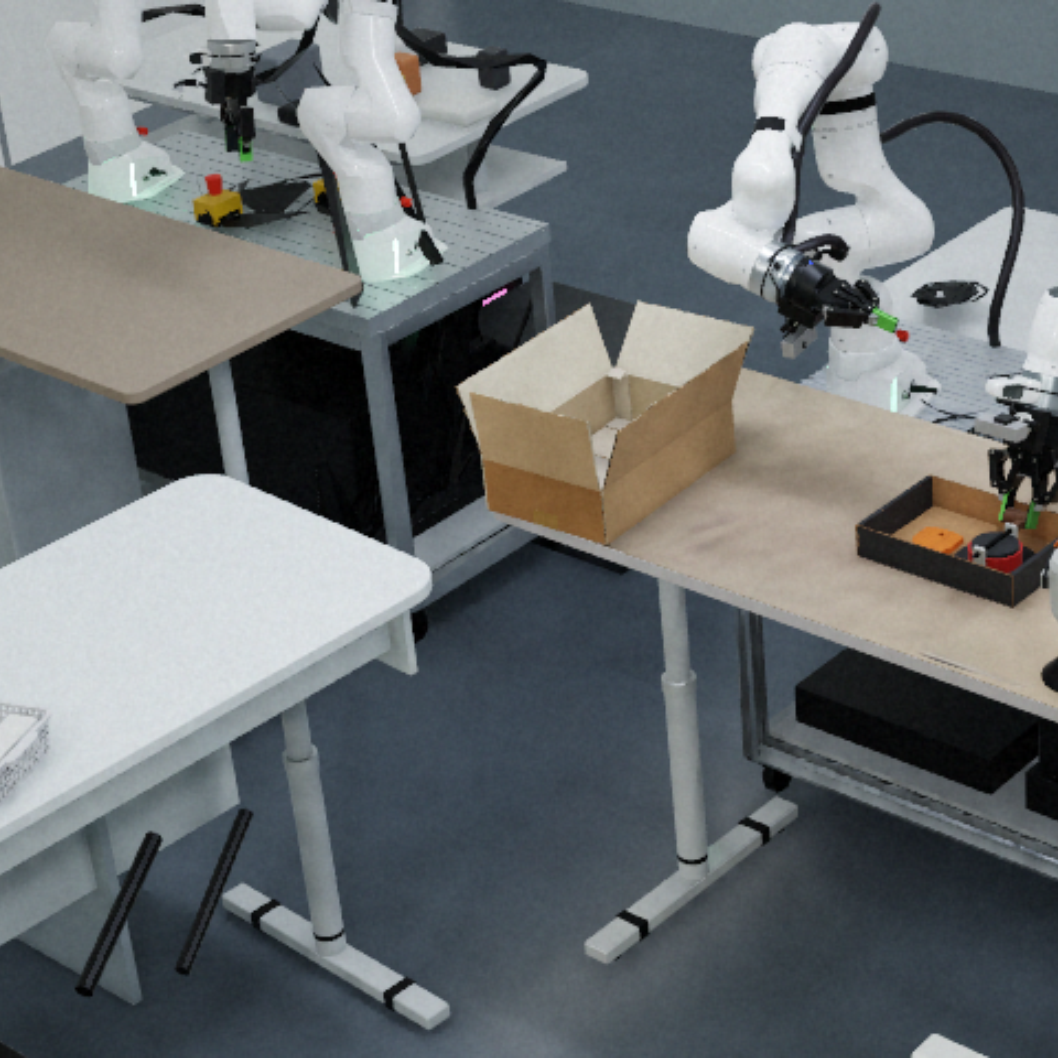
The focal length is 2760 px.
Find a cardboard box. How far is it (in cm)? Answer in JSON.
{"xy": [585, 468], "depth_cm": 422.1}
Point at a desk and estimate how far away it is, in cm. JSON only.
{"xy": [148, 322], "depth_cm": 526.2}
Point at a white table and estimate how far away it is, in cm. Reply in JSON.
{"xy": [243, 605], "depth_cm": 432.8}
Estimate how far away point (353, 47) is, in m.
5.426
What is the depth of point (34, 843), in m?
4.009
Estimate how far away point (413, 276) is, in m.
5.596
